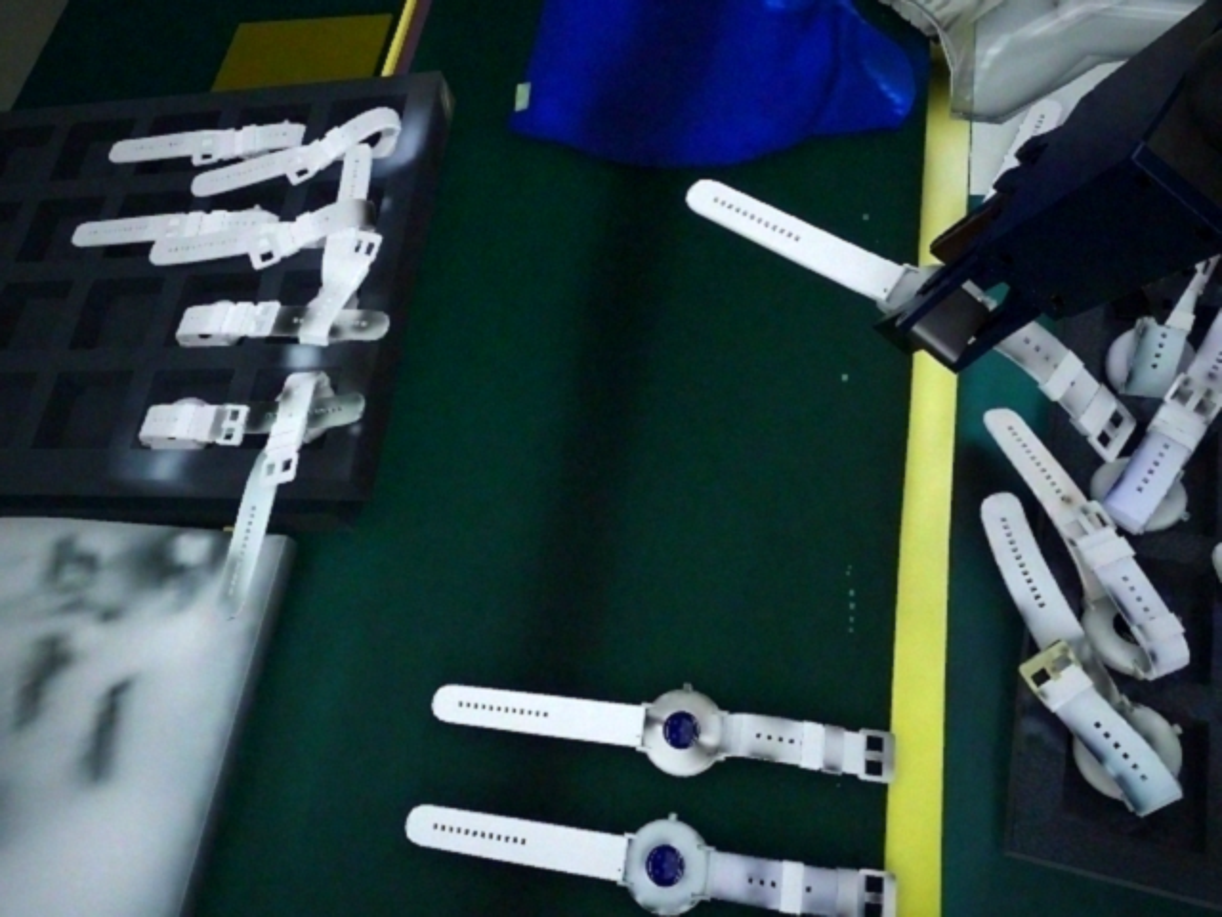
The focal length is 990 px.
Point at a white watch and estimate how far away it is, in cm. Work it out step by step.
Position in the image: (1102, 568)
Opposite edges: (983, 416), (1165, 673)
Span in the image = sqrt((1165 - 983)**2 + (673 - 416)**2) = 315 px
True span ~ 15.5 cm
Distance = focal length * true span / span in the image = 990 * 15.5 / 315 = 48.7 cm
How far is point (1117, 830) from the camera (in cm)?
46.5
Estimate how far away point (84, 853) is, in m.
0.565
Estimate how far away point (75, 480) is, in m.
0.633
